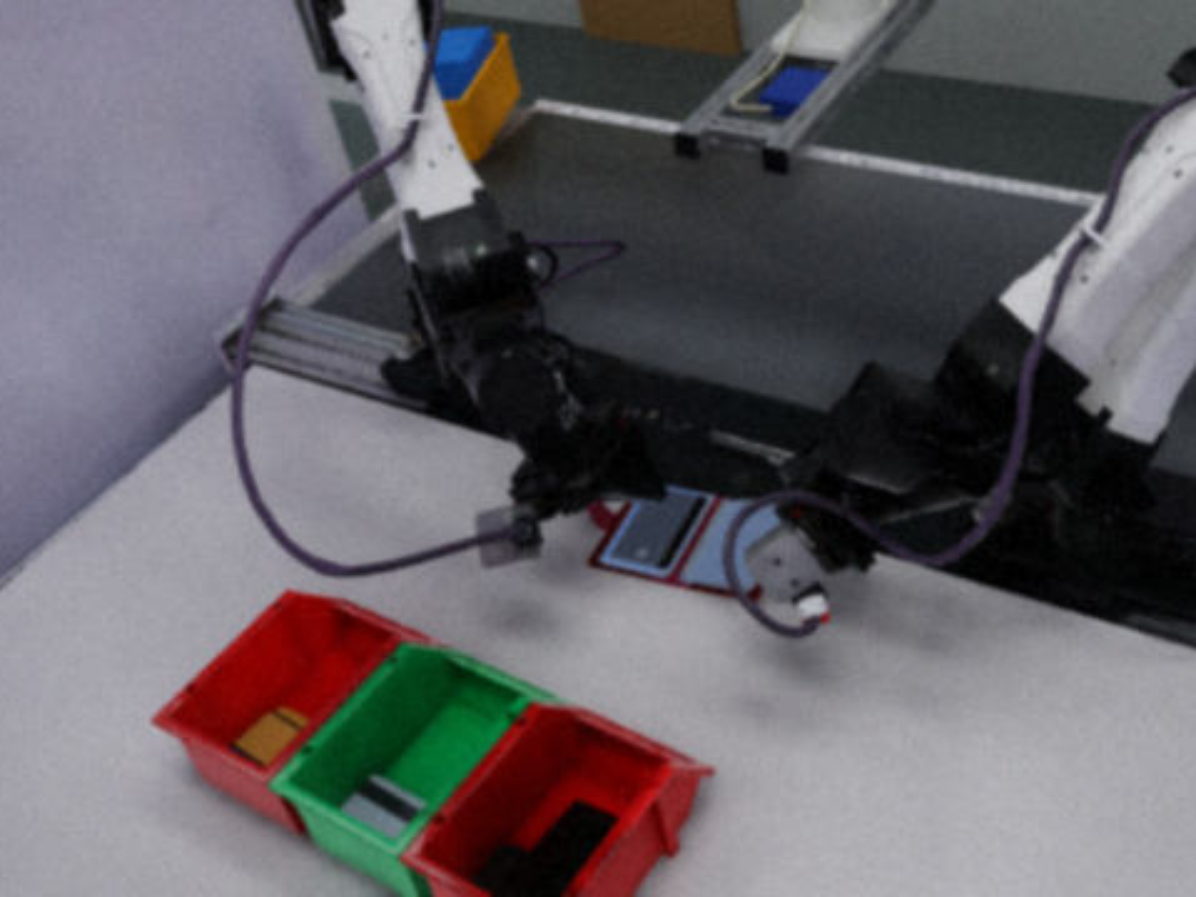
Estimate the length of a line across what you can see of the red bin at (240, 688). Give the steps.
True size ≈ 16.9 cm
Edge pixels: (216, 789), (360, 607)
Apparent size = √((360 − 216)² + (789 − 607)²) = 232 px
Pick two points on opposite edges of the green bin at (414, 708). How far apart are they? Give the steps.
True size ≈ 16.9 cm
Edge pixels: (337, 856), (481, 663)
Apparent size = √((481 − 337)² + (856 − 663)²) = 241 px
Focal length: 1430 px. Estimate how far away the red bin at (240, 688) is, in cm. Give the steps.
Depth = focal length × true size ÷ apparent size = 1430 × 16.9 ÷ 232 = 104.2 cm
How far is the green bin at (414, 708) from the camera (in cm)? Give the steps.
Depth = focal length × true size ÷ apparent size = 1430 × 16.9 ÷ 241 = 100.3 cm
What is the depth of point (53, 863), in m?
1.040
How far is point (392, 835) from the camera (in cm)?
100.2
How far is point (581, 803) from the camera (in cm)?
101.7
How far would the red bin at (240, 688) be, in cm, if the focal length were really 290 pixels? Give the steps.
Depth = focal length × true size ÷ apparent size = 290 × 16.9 ÷ 232 = 21.1 cm
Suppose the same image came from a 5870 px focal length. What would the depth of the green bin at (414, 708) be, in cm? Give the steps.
Depth = focal length × true size ÷ apparent size = 5870 × 16.9 ÷ 241 = 411.6 cm
